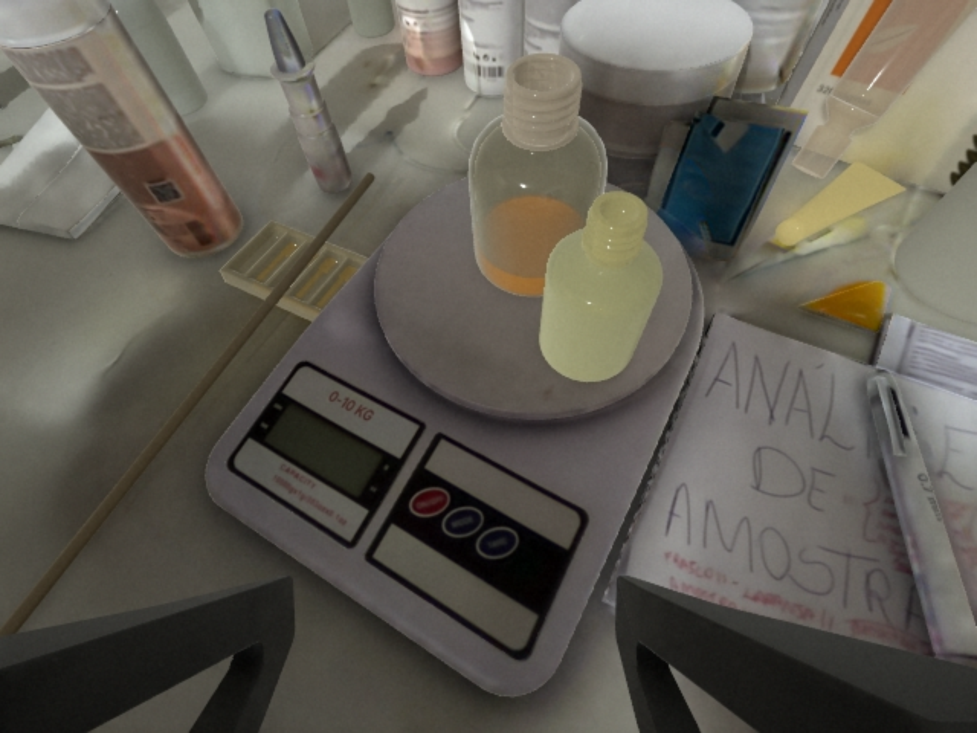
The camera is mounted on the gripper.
I want the one farther from the camera, the open clear glass bottle at (528, 156) or the slim tube container at (335, 159).
Answer: The slim tube container sits farther back.
Quick check: the pale yellow dropper bottle at (605, 297) wider than 90 millimetres? True or false?
Answer: False
Depth to the pale yellow dropper bottle at (605, 297), please.
Answer: It's about 157 millimetres away.
